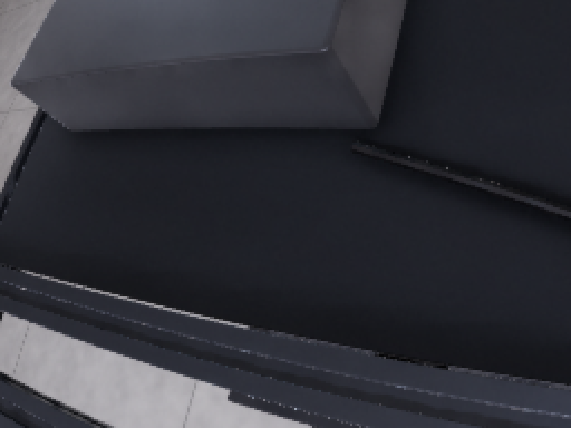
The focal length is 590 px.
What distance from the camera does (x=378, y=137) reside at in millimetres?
311

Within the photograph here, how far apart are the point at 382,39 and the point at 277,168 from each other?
0.09m

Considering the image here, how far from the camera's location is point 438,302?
0.848ft

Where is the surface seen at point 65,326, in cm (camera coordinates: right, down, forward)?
(-12.9, 6.6, 32.5)

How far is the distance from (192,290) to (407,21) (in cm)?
20.3

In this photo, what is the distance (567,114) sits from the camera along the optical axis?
26.5cm

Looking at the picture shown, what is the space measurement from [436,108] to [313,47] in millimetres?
81

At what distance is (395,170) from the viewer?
297mm

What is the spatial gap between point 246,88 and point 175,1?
7.8 centimetres

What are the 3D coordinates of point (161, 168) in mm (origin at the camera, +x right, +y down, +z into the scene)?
(-81, -30, 377)

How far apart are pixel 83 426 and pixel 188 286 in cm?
9.9

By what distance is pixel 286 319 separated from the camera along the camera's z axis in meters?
0.29

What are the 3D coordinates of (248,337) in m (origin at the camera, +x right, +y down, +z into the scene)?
(-0.017, 0.057, 0.267)

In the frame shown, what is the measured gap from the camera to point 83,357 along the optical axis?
1.33 m

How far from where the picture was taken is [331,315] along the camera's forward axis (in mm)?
280

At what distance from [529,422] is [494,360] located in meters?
0.04

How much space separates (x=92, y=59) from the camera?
0.34 meters

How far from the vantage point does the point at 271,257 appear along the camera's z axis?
31.0 centimetres
